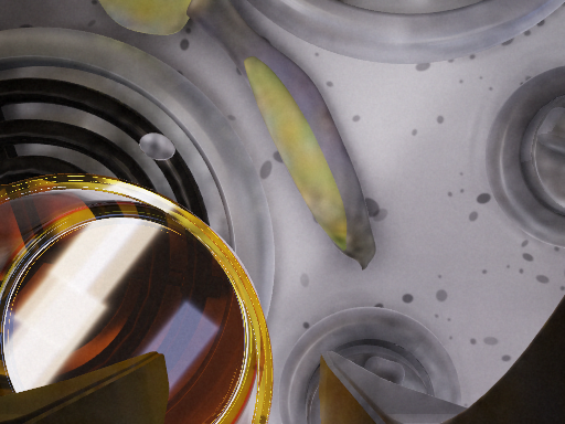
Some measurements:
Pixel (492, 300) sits 18.6 cm from the camera.
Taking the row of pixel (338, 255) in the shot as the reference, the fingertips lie below it.
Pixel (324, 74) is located 9.7 cm from the end effector's fingertips.
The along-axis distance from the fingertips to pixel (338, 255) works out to 6.0 cm.
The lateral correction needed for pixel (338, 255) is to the right.
